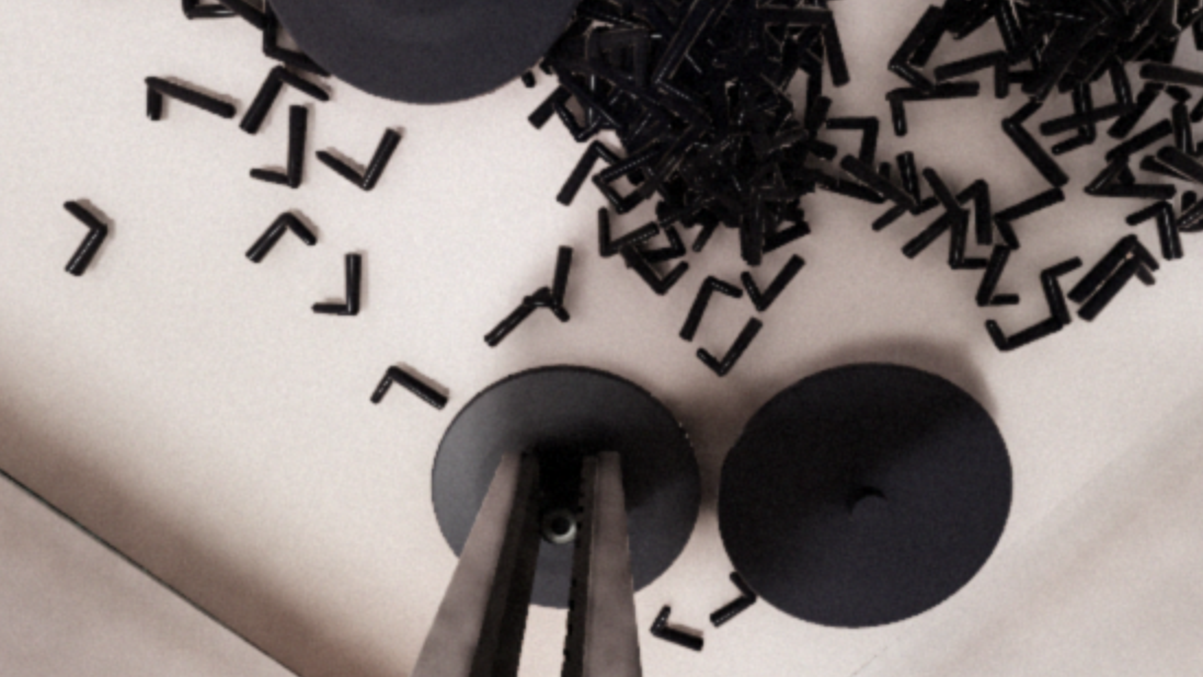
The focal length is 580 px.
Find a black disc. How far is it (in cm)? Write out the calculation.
Position in the image: (903, 509)
Endpoints: (717, 495), (1011, 495)
Size in the image = 1011 - 717 = 294 px
Actual size ≈ 6.3 cm
Depth = focal length × actual size / size in the image = 580 × 6.3 / 294 = 12.4 cm
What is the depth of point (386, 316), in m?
0.130
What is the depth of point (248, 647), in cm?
14.9
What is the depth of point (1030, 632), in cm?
13.6
